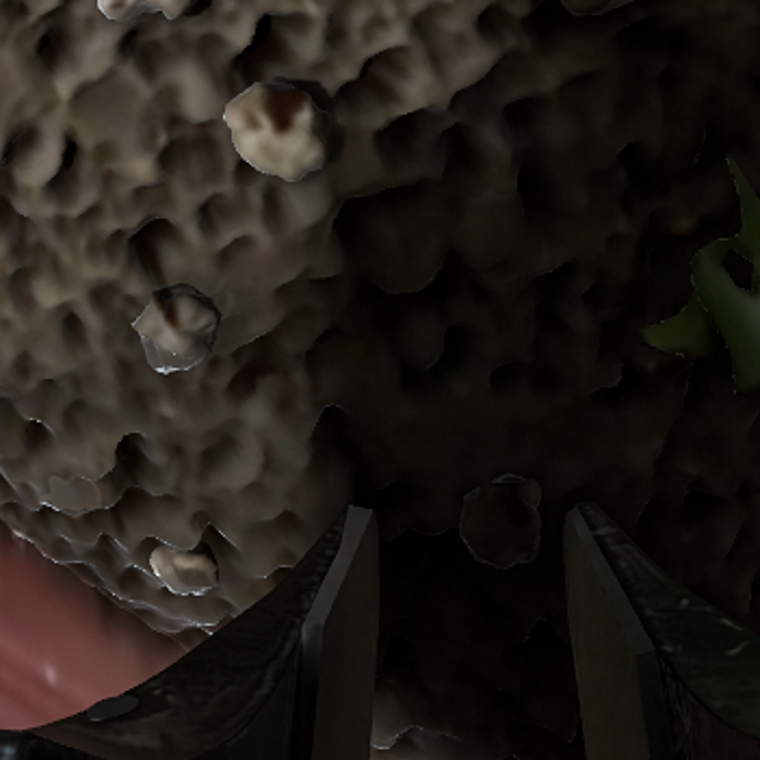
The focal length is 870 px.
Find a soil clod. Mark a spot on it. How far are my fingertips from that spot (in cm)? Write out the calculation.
Where the fingertips would meet: pixel (466, 500), depth ≈ 14.1 cm
Soil clod: pixel (499, 542), depth ≈ 14.0 cm
Forward = object depth - fingertip depth = 14.0 - 14.1 = -0.1 cm
Right of the fingertips ≈ 0.5 cm
Down from the fingertips ≈ 0.7 cm
Distance = √(forward² + right² + down²) = √((-0.1)² + 0.5² + 0.7²) = 0.9 cm
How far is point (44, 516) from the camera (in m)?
0.166
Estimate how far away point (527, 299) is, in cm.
14.1
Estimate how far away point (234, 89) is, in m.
0.127
